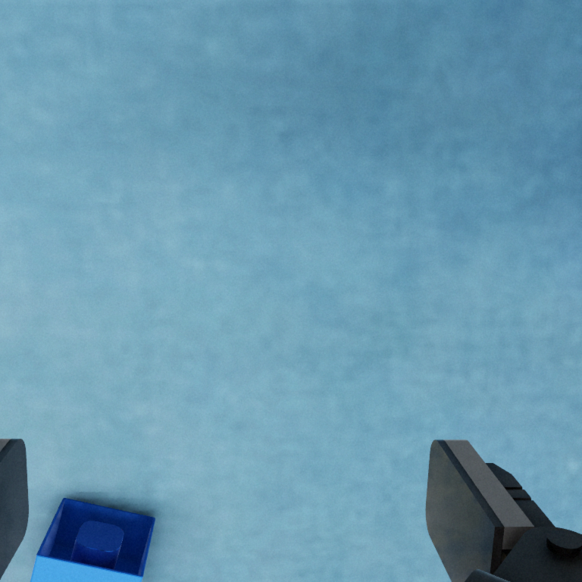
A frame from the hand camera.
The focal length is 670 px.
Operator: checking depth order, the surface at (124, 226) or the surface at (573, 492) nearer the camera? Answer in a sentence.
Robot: The surface at (124, 226) is nearer the lens.
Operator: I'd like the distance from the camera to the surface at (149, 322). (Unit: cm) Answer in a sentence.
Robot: I'd estimate 42.5 cm.
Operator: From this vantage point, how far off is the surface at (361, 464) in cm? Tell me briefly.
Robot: Roughly 46.1 cm.
